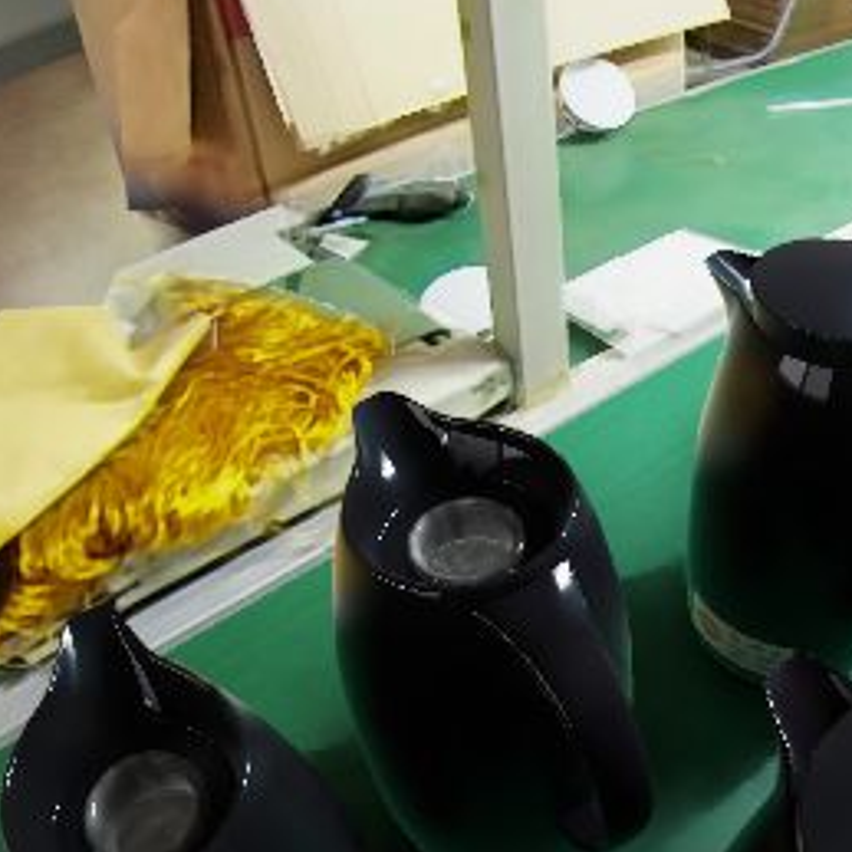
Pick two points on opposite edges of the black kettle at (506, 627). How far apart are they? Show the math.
Physical size ~ 10.3 cm
Endpoints: (335, 654), (624, 609)
Apparent size = sqrt((624 - 335)**2 + (654 - 609)**2) = 292 px
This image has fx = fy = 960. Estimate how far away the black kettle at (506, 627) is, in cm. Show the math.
Depth = focal length * physical size / apparent size = 960 * 10.3 / 292 = 33.9 cm
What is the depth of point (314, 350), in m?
0.61
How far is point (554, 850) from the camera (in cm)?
38.6
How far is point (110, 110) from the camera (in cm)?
103.1
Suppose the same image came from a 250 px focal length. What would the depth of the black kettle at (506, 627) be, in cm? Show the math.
Depth = focal length * physical size / apparent size = 250 * 10.3 / 292 = 8.8 cm
